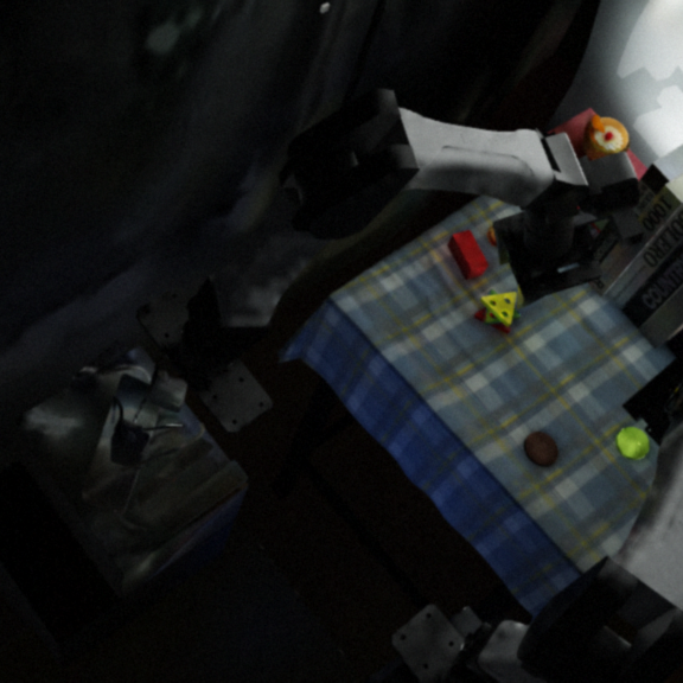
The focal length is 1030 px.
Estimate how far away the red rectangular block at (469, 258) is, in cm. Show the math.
Physical span ≈ 6.5 cm
Opposite edges: (457, 233), (478, 276)
Apparent span = sqrt((478 - 457)^2 + (276 - 233)^2) = 48 px
Distance = focal length * physical span / apparent span = 1030 * 6.5 / 48 = 139.5 cm
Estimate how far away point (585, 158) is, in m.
1.12
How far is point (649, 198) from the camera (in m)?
1.31
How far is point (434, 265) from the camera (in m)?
1.42
